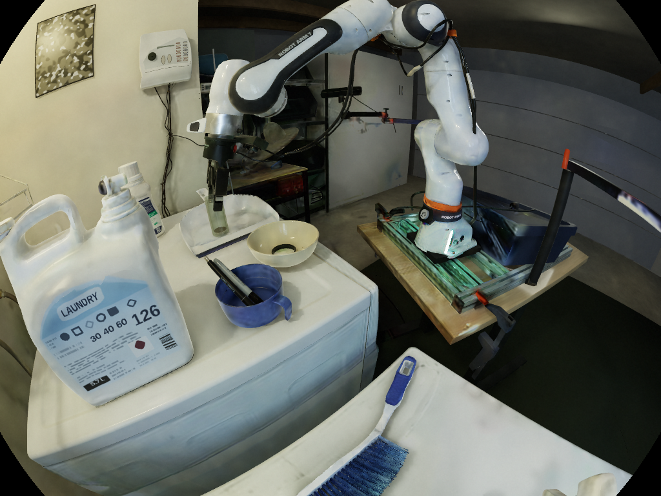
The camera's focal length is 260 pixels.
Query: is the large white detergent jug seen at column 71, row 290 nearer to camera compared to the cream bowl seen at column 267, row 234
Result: Yes.
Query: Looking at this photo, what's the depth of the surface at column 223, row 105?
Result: 0.464 m.
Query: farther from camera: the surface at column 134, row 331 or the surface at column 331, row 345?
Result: The surface at column 331, row 345.
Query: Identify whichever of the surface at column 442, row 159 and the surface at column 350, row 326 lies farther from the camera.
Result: The surface at column 442, row 159.
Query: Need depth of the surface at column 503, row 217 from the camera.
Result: 0.649 m.
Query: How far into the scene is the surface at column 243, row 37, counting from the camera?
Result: 1.248 m.
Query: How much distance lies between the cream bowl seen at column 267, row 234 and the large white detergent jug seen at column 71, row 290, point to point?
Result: 0.410 m.
